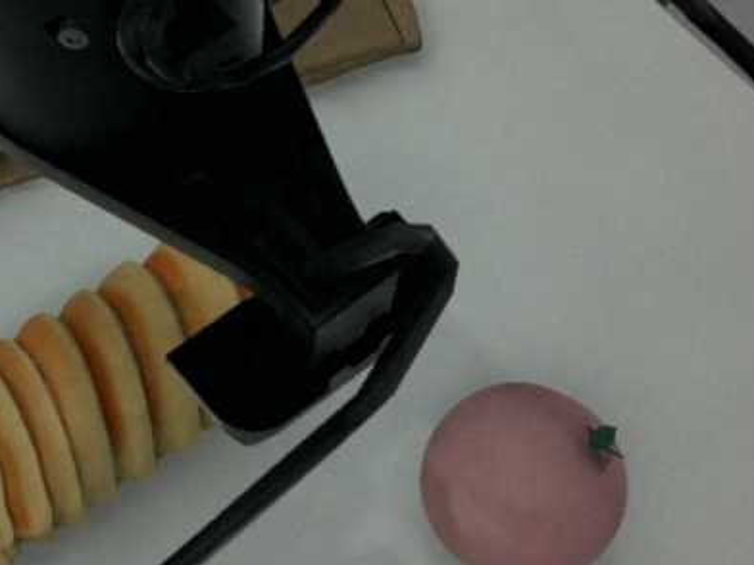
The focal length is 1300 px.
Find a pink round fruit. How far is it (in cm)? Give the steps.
Pixel: (541, 458)
Edge pixels: (430, 438), (617, 531)
Size in the image = sqrt((617 - 430)^2 + (531 - 438)^2) = 209 px
Physical size: about 6.1 cm
Distance = focal length * physical size / size in the image = 1300 * 6.1 / 209 = 37.9 cm
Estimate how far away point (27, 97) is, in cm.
22.5
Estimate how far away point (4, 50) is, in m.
0.21
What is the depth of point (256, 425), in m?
0.24
